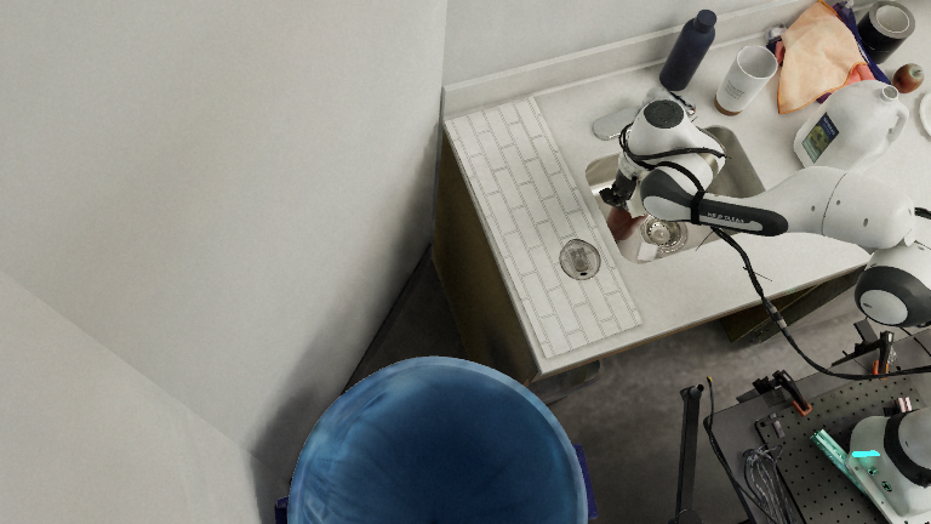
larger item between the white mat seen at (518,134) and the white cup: white mat
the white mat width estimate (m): 0.2
